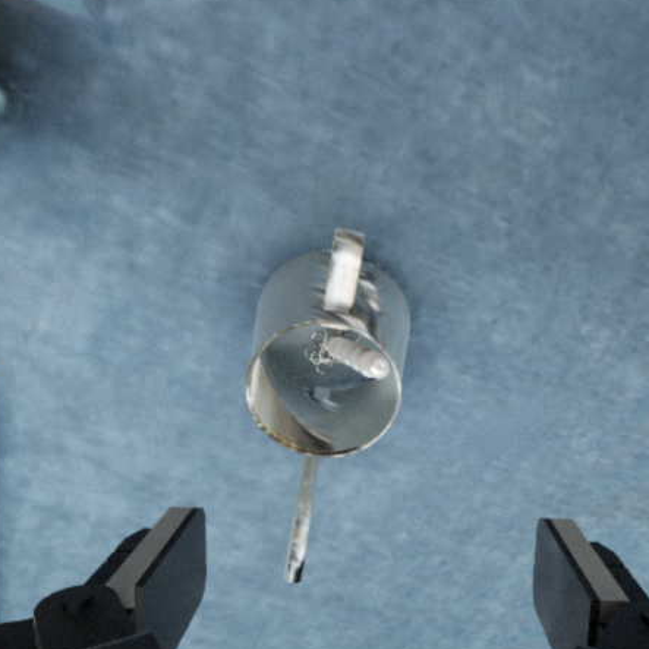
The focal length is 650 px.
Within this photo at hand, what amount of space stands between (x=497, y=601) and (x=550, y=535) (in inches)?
12.12

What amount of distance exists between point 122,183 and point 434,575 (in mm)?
286

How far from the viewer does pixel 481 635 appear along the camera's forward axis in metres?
0.412

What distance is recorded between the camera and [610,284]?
315 mm

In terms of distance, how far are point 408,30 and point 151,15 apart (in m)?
0.108

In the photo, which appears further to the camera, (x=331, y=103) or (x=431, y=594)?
(x=431, y=594)

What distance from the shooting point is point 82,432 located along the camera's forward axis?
14.56 inches

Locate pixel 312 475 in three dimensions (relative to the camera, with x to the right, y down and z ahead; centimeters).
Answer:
(-0.5, 7.2, 30.5)

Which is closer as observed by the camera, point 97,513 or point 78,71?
point 78,71

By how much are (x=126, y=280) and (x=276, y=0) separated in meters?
0.147

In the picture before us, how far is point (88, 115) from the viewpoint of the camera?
304mm

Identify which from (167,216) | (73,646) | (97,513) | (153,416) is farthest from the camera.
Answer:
(97,513)

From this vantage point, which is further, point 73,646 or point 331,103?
point 331,103

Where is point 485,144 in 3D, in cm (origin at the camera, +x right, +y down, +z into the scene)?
(7.4, -8.2, 29.4)

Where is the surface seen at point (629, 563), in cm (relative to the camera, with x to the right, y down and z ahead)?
(18.9, 14.8, 38.2)

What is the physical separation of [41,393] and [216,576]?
0.153 metres

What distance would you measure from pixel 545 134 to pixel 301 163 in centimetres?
11.2

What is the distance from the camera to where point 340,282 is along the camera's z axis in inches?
10.19

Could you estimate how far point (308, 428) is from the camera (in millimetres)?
298

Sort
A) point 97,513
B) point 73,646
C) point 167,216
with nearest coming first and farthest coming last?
point 73,646, point 167,216, point 97,513

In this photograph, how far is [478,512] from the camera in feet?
1.226

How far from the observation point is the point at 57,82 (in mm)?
299

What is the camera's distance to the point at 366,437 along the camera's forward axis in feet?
0.911
